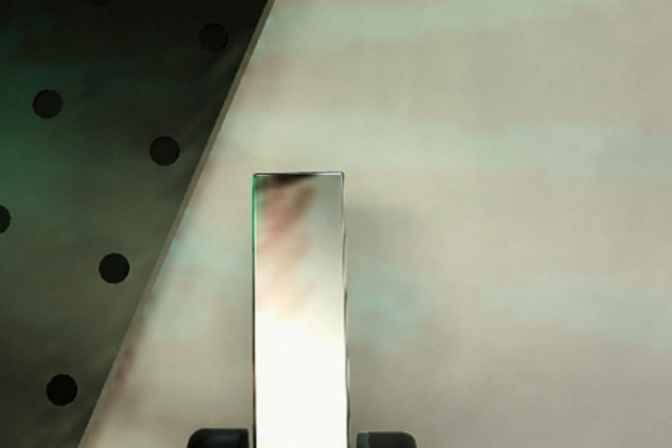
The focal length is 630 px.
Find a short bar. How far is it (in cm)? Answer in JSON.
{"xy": [314, 328], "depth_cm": 8.3}
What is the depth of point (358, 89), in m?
0.134
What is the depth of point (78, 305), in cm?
12.4
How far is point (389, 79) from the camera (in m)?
0.134
